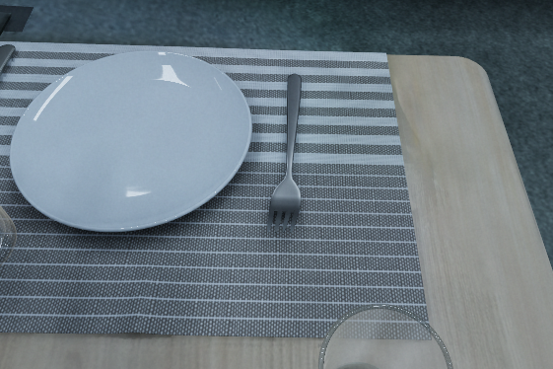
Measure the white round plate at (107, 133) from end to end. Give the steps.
True span ≈ 20.2 cm
Edge pixels: (11, 175), (249, 107)
Apparent span = √((249 - 11)² + (175 - 107)²) = 248 px
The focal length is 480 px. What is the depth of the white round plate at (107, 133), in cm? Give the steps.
Depth = focal length × true span / apparent span = 480 × 20.2 / 248 = 39.1 cm
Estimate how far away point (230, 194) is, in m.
0.405
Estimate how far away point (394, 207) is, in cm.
40.3
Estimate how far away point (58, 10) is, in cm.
149.9
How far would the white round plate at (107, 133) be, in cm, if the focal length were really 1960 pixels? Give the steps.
Depth = focal length × true span / apparent span = 1960 × 20.2 / 248 = 159.6 cm
